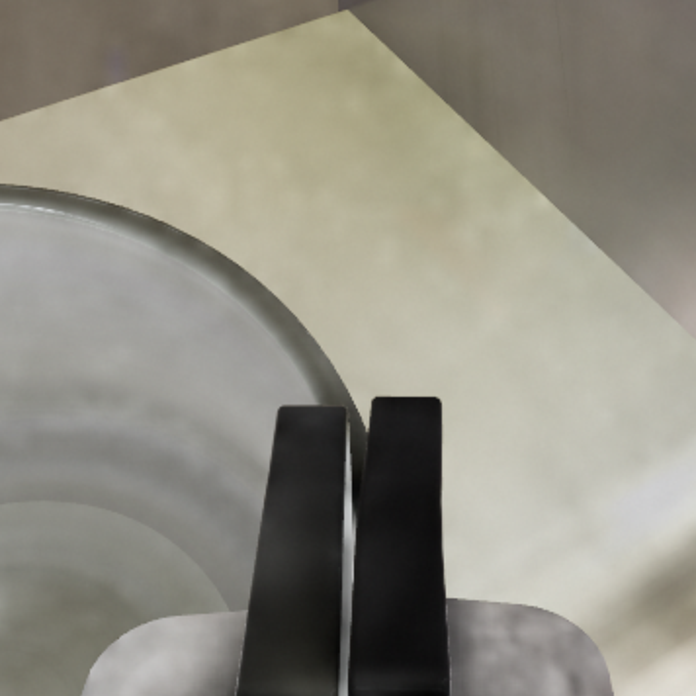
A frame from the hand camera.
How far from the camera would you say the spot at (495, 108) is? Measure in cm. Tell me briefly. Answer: Roughly 22.9 centimetres from the viewpoint.
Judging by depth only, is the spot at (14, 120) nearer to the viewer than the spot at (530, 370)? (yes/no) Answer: No
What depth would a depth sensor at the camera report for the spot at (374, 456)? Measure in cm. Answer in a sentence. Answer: I'd say 8.6 centimetres.
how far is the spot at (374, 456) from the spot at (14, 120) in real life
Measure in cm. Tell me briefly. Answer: Roughly 19.8 centimetres in a straight line.
